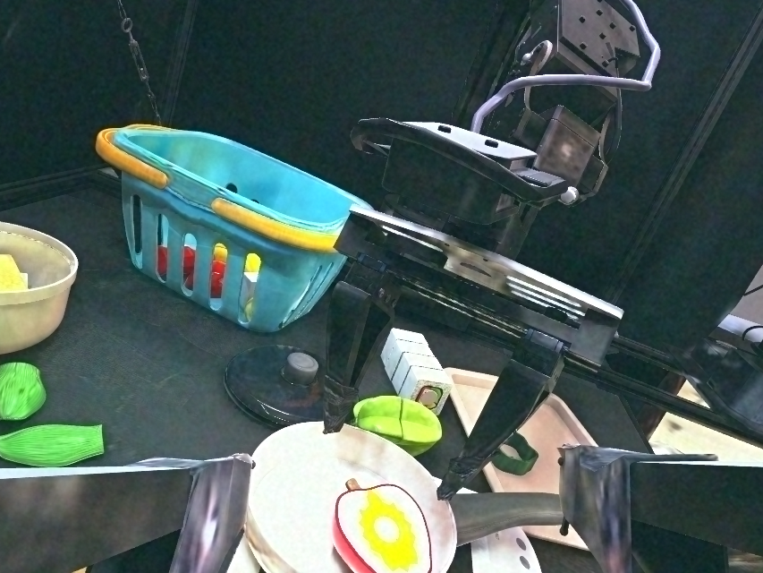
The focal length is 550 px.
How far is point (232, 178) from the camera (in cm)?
64.1
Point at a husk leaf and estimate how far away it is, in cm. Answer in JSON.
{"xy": [72, 439], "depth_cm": 33.0}
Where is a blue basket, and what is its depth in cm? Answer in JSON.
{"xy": [284, 223], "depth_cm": 45.0}
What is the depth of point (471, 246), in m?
0.263
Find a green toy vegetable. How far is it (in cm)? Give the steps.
Pixel: (420, 428)
Opposite edges: (415, 455), (423, 405)
Apparent span = √((423 − 415)² + (455 − 405)²) = 51 px
Physical span ≈ 4.2 cm
Distance = focal length × physical span ÷ apparent span = 550 × 4.2 ÷ 51 = 45.3 cm
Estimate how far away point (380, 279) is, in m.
0.290
